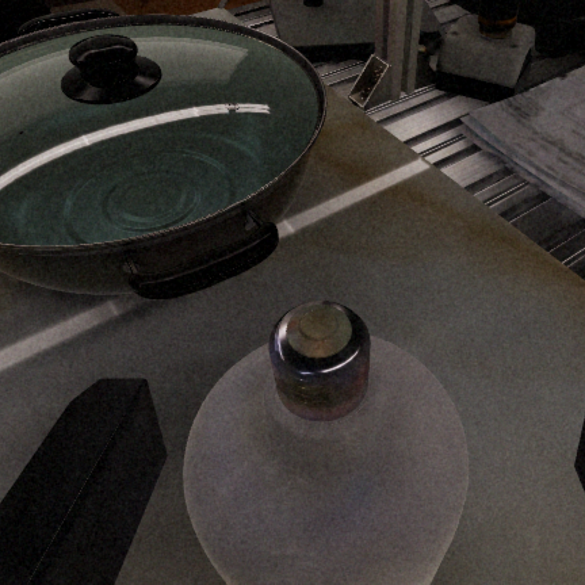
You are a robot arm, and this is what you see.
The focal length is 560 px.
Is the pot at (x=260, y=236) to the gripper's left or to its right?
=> Going by the photo, left.
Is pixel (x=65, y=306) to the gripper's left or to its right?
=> Going by the photo, left.
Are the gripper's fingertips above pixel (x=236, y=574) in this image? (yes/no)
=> Yes.
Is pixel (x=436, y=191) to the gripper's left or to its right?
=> Going by the photo, right.
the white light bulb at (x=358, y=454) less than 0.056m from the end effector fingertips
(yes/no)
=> No
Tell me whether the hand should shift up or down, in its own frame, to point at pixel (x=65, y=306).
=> It's down in the gripper's frame.
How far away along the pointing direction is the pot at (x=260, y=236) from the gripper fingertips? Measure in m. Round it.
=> Approx. 0.20m.
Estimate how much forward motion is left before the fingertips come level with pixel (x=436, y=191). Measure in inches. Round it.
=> Approx. 14in.
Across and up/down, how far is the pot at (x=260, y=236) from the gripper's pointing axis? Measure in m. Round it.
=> You'd move 0.06m left and 0.06m down.
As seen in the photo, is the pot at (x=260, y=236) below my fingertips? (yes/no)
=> No.
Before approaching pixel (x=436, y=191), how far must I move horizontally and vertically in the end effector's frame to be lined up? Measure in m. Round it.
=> The gripper should go 0.06m right and 0.09m down.
